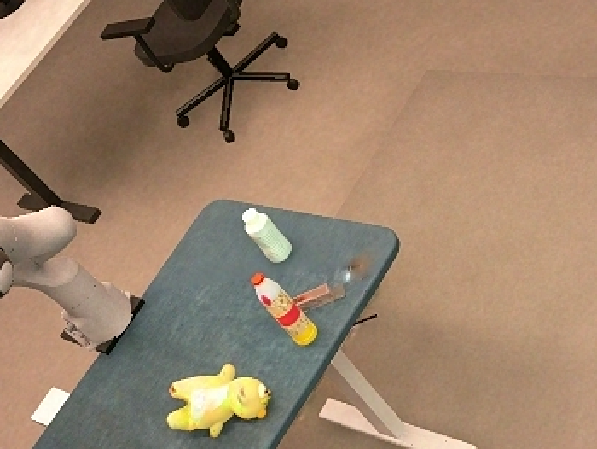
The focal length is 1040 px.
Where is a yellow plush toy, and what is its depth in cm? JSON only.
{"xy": [215, 403], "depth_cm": 228.3}
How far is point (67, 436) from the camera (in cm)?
255.8
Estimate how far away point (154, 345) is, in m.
2.622
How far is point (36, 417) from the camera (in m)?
2.726
